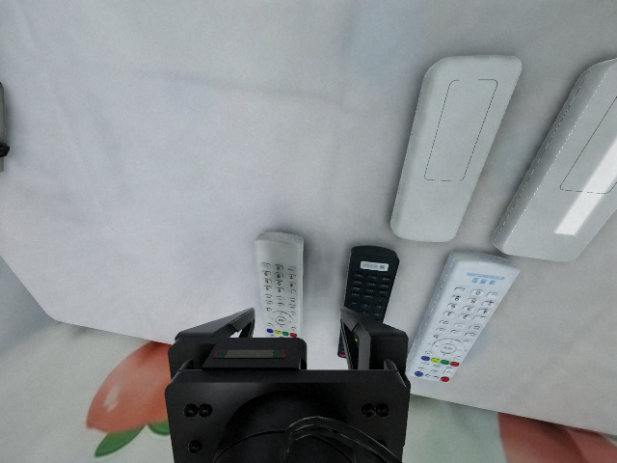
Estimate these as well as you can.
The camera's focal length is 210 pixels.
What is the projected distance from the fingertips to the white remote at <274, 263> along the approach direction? Around 3.3 centimetres
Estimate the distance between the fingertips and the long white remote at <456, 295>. Around 14.8 centimetres
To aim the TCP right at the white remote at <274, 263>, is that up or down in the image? Up
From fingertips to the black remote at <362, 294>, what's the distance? Around 7.2 centimetres
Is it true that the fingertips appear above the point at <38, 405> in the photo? Yes
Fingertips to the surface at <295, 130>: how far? Around 16.2 centimetres
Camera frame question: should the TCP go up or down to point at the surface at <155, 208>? Up
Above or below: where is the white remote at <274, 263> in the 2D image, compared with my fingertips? Above
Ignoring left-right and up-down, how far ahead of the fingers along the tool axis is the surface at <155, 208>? Around 6.5 centimetres
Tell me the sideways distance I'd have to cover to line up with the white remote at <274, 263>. 2.6 centimetres left
